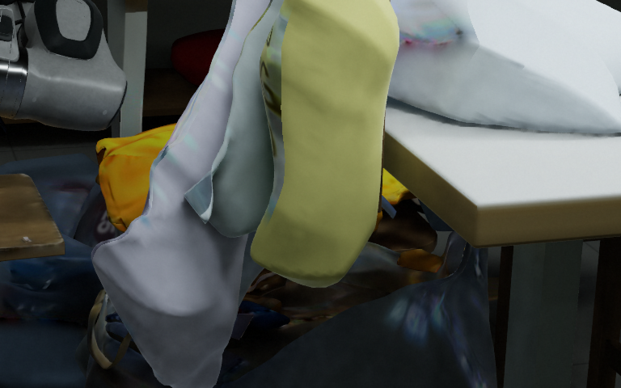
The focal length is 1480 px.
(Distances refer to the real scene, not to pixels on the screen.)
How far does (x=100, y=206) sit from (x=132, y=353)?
50.63 inches

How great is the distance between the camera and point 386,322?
1745mm

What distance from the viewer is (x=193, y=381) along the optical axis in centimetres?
156.8

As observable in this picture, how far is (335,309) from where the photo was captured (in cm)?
192.2

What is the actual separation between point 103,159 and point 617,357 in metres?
0.945

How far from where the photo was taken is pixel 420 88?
1.492 meters

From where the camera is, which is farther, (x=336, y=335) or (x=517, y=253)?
(x=336, y=335)

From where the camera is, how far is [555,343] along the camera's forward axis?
57.61 inches

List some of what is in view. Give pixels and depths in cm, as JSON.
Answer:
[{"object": "orange-brown scrap", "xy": [432, 263], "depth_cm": 199.3}, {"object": "yellow printed plastic bag", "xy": [330, 106], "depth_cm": 131.8}, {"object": "tan strap", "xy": [106, 363], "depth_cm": 182.9}, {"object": "crumpled yellow cloth", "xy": [138, 142], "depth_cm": 207.4}]

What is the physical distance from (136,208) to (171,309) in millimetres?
610

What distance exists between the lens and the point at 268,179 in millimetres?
1420

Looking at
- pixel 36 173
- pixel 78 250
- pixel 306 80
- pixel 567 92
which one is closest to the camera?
pixel 306 80

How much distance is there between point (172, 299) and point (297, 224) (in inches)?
6.45

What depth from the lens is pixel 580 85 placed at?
4.749 feet

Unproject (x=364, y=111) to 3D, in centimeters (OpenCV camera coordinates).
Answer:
(4.8, -7.3, 132.6)

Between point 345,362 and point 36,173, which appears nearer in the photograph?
point 345,362

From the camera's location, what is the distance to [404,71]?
4.938ft

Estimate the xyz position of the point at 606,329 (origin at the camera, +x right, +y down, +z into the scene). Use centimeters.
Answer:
(50.0, 22.8, 249.6)
